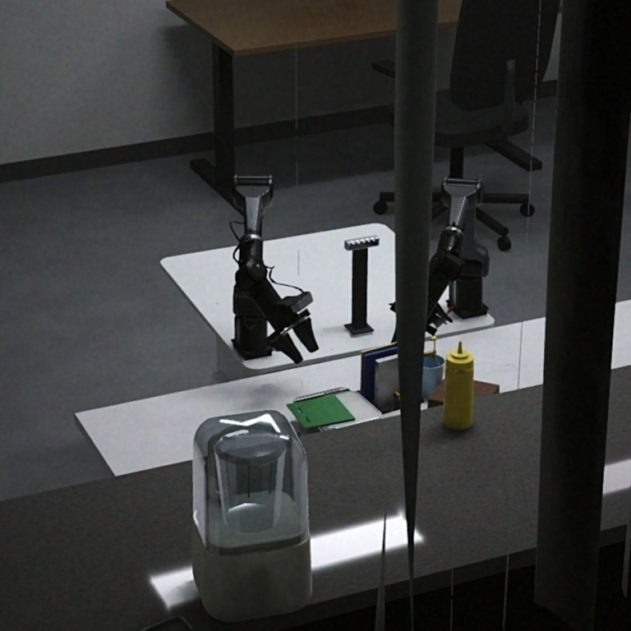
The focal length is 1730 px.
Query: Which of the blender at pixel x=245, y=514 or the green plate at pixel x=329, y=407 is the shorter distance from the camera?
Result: The blender
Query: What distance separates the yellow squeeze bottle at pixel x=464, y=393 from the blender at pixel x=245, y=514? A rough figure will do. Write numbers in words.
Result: Eighty-five centimetres
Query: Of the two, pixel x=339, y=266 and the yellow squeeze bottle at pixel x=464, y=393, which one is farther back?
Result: Pixel x=339, y=266
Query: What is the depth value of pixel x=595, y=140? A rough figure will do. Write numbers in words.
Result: Two hundred eighty-four centimetres
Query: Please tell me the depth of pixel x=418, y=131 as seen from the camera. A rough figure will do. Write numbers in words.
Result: Two hundred seventy-five centimetres
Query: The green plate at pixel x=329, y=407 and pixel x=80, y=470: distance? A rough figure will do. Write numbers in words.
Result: One hundred forty-nine centimetres
